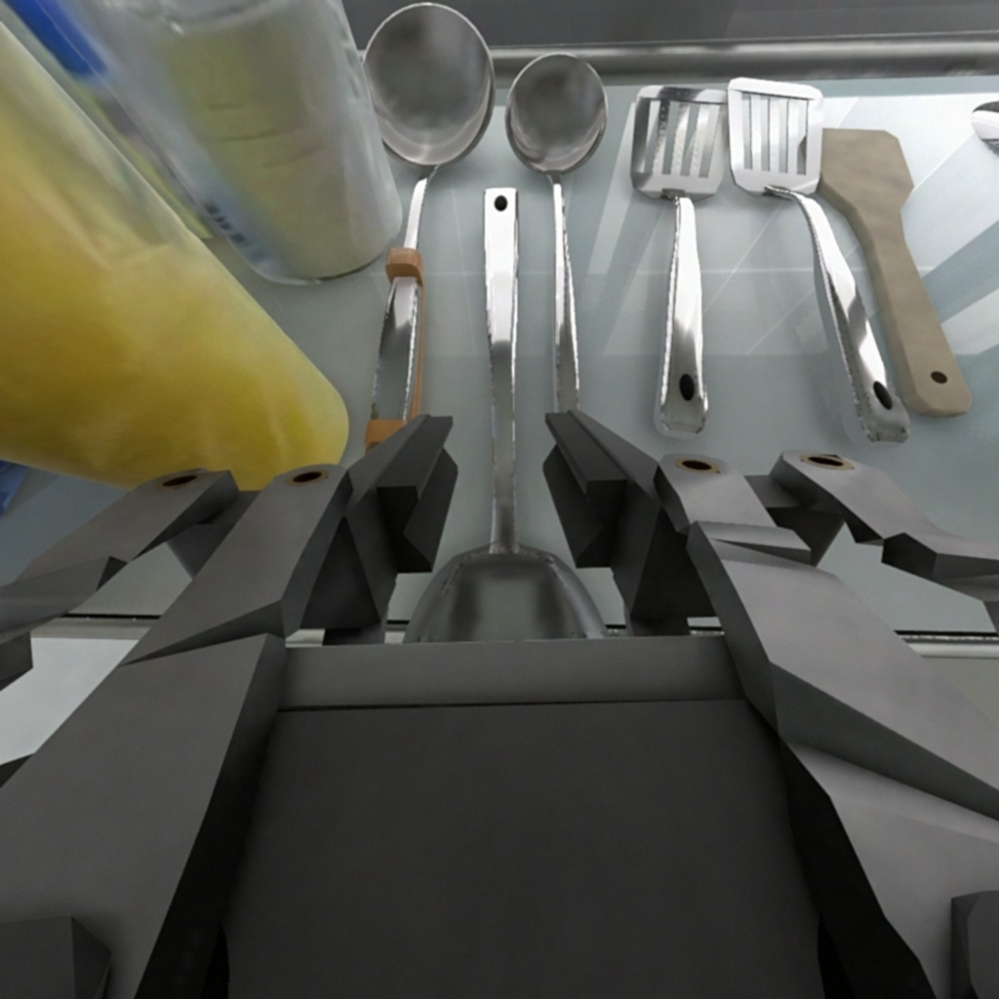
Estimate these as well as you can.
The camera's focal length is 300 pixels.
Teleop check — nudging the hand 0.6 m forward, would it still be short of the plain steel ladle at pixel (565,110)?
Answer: No
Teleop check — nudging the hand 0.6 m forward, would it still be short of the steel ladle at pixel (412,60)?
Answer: No
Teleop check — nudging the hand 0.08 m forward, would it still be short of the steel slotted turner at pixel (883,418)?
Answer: No
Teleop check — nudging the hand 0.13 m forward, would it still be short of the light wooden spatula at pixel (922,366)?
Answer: No
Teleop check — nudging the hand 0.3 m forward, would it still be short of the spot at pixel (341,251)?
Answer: No
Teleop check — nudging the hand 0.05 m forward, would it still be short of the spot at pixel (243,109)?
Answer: Yes
